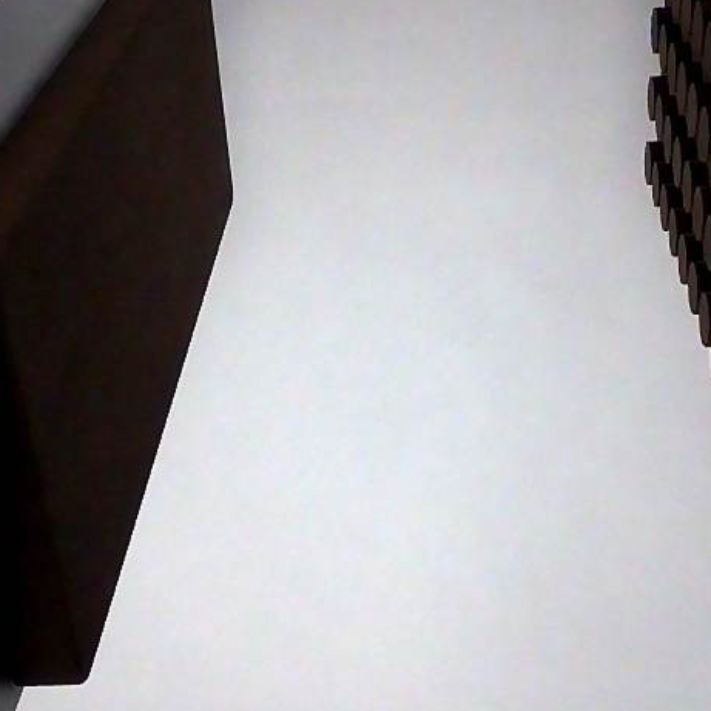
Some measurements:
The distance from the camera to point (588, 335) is 0.150 meters.
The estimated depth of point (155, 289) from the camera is 0.076 meters.
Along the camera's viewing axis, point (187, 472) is 0.164 meters out.
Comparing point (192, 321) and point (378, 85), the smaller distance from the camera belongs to point (192, 321).
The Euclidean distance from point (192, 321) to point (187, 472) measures 0.080 meters.
